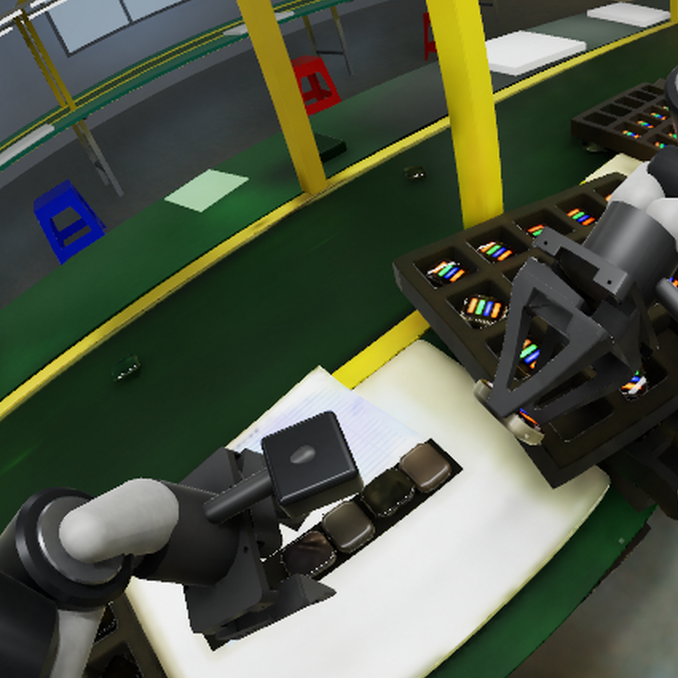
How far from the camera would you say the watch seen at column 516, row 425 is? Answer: Close to 0.269 meters.
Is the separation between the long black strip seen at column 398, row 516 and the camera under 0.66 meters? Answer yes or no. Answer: yes
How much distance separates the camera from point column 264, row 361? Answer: Its depth is about 0.706 meters.
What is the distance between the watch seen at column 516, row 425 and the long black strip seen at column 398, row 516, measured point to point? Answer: 0.238 meters or so.
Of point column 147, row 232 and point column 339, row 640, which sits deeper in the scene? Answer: That's point column 147, row 232.
